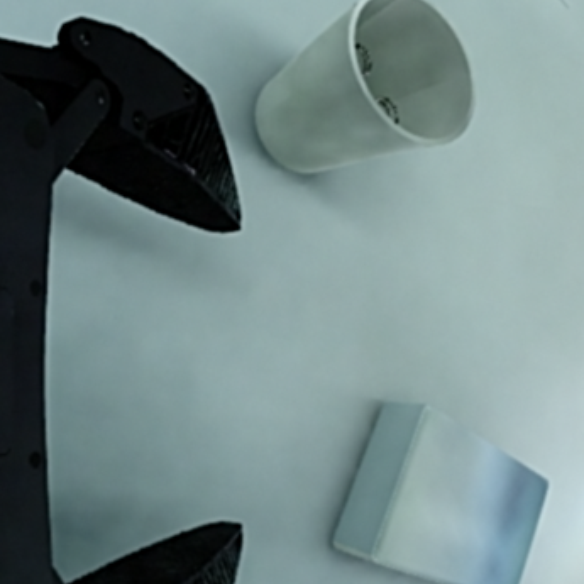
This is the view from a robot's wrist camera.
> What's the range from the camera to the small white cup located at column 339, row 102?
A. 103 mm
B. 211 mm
B. 211 mm
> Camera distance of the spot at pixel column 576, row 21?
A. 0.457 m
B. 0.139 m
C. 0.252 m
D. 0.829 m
A. 0.457 m
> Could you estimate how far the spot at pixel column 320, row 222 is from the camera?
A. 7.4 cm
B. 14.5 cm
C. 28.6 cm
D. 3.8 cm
C. 28.6 cm
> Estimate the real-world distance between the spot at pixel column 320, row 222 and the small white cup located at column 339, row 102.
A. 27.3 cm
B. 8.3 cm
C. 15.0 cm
B. 8.3 cm
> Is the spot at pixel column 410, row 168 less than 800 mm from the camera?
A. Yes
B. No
A. Yes
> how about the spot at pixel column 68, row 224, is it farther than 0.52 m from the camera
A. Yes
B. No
B. No
